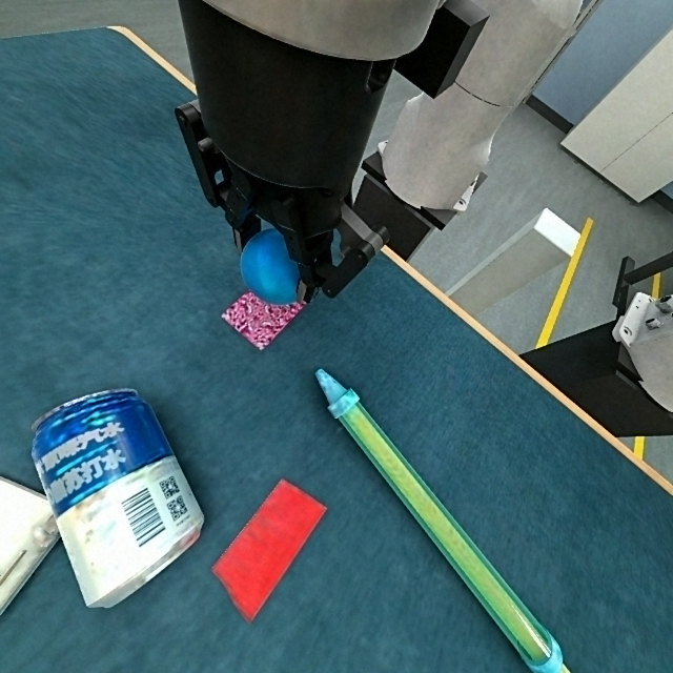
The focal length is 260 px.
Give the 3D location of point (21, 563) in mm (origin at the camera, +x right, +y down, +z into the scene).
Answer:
(-205, 148, 170)

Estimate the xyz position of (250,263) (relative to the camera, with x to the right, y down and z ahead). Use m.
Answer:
(-0.067, -0.057, 0.203)

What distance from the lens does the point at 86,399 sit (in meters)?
0.170

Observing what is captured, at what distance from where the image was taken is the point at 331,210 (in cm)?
13.3

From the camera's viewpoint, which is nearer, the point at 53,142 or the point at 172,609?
the point at 172,609

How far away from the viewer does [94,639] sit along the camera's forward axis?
170 mm

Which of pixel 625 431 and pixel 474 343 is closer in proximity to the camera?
pixel 474 343

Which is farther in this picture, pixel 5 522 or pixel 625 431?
pixel 625 431

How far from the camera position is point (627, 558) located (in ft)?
0.940

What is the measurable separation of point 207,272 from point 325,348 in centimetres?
15.5

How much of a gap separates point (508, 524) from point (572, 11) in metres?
0.504

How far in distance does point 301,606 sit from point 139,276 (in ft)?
1.080

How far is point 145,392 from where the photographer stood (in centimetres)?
23.0

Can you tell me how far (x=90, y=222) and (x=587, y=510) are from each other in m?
0.631

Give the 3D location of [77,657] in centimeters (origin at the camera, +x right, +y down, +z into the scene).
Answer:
(-16.4, 20.3, 16.5)

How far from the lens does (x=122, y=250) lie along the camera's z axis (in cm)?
27.4

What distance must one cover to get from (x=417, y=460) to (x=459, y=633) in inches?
5.31

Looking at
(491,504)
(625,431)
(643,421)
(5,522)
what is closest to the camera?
(5,522)

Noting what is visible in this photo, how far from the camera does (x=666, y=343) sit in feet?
1.225

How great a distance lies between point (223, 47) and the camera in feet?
0.248

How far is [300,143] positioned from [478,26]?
0.100 meters

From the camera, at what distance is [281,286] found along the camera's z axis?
0.207 meters

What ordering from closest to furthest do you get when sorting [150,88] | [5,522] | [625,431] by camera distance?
[5,522] → [150,88] → [625,431]
